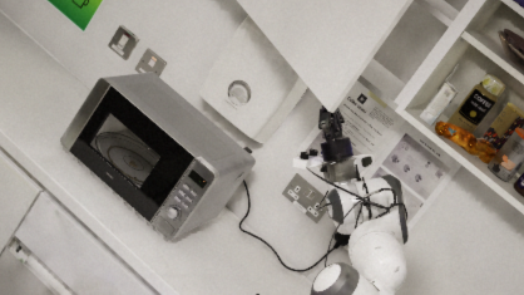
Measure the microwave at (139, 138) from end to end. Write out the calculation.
Actual size ≈ 50.9 cm
Edges: (86, 96), (224, 206)
Size in the image = √((224 - 86)² + (206 - 96)²) = 176 px
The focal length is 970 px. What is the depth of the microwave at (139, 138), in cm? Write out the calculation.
Distance from the camera = focal length × actual size / size in the image = 970 × 50.9 / 176 = 280.5 cm
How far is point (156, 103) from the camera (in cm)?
276.0
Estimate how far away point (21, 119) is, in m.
2.776
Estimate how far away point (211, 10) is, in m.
3.034
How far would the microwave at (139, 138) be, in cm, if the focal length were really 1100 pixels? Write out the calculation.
Distance from the camera = focal length × actual size / size in the image = 1100 × 50.9 / 176 = 318.1 cm
